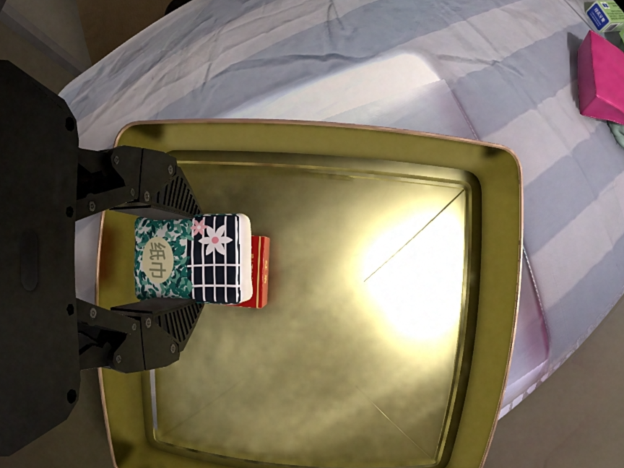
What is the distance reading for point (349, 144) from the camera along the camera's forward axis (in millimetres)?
238

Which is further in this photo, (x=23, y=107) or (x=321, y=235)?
(x=321, y=235)

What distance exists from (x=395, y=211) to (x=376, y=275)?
0.177ft

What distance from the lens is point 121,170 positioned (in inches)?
4.41

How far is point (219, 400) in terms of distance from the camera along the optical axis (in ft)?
0.85

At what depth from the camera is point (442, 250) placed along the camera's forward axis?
261mm

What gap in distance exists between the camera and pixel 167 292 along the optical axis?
182 millimetres

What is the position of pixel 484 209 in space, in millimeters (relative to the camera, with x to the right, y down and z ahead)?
(147, -20, 256)

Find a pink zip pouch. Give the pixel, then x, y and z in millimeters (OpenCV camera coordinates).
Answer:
(594, 92), at (285, -139, 225)

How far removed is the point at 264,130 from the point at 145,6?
1.43 metres

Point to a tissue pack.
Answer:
(162, 263)

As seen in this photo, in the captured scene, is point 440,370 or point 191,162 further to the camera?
point 191,162

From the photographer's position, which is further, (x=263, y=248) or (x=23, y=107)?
(x=263, y=248)

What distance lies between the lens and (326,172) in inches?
10.73

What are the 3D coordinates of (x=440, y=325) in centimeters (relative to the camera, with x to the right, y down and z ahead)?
(10.8, 7.7, 25.7)

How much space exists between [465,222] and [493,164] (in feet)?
0.19

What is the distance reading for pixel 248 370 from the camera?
0.858ft

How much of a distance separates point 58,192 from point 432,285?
0.850 ft

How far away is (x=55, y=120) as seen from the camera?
6.0cm
